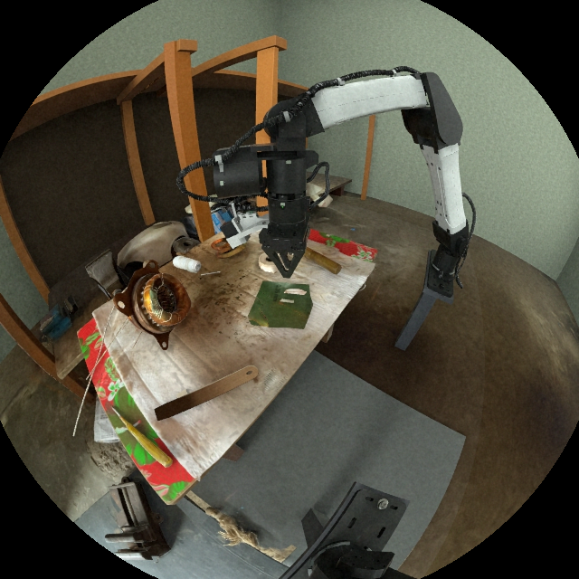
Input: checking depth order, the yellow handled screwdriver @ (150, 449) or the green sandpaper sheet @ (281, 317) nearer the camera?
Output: the yellow handled screwdriver
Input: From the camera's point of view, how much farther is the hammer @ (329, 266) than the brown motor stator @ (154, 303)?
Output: 18.1 cm
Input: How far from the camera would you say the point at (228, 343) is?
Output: 33.3 cm
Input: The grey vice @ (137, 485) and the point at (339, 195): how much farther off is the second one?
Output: 159.5 cm
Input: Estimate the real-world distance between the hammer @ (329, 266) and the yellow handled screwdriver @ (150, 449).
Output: 45.1 cm
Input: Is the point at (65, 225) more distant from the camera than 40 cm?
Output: yes
